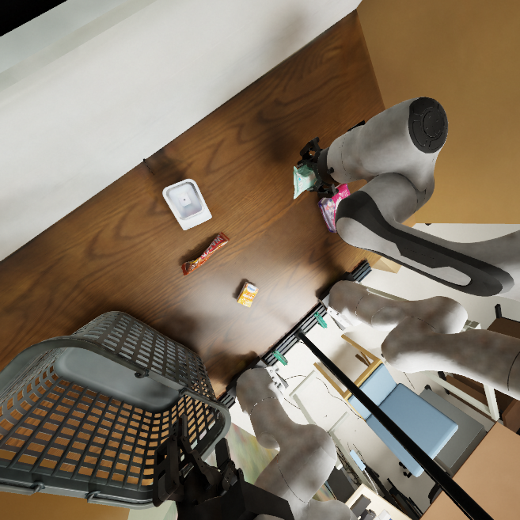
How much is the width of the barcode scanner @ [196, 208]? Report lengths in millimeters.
89 mm or so.
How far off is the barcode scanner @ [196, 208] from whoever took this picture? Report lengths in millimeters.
Approximately 568 mm.
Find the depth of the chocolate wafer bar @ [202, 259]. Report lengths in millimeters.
Looks like 621 mm.
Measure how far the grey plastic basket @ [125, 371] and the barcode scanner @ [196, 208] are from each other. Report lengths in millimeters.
It comes to 539 mm.
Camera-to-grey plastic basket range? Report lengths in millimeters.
The depth is 626 mm.
